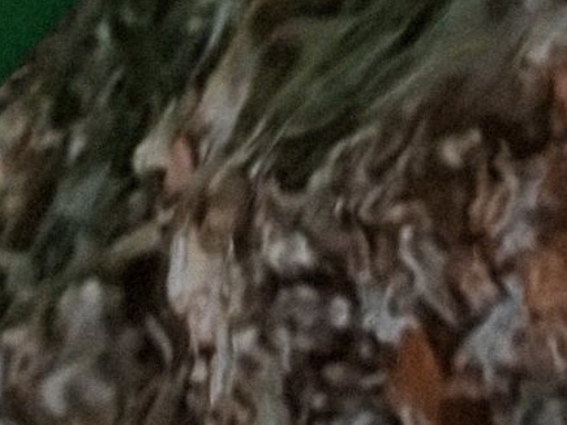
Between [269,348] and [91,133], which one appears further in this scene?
[91,133]

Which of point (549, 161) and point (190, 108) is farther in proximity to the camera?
point (190, 108)

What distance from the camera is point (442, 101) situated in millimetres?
620

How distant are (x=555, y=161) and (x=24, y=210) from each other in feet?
0.478

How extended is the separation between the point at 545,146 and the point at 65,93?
151mm

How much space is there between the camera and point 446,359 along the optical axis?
1.980ft

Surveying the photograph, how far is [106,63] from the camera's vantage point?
72.5 cm

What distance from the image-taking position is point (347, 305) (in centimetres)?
62.0

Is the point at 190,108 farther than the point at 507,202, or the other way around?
the point at 190,108

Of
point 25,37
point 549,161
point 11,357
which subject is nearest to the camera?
point 549,161

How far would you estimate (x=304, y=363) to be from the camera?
2.043 feet

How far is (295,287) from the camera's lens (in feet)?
2.052

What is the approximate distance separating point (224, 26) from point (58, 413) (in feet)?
0.263

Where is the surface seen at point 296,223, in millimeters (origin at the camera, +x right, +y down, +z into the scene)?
(2, 2, 627)

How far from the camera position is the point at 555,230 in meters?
0.590

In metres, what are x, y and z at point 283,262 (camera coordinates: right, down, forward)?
(0.000, 0.008, 0.626)

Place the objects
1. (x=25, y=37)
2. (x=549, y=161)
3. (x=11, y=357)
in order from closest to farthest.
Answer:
1. (x=549, y=161)
2. (x=11, y=357)
3. (x=25, y=37)

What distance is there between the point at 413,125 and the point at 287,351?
0.132 feet

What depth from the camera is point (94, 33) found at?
2.402ft

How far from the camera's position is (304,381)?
62.3 cm

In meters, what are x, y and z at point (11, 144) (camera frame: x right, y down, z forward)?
(-0.050, -0.012, 0.729)

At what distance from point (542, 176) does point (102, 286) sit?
0.107 m

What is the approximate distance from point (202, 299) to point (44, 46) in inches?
3.98
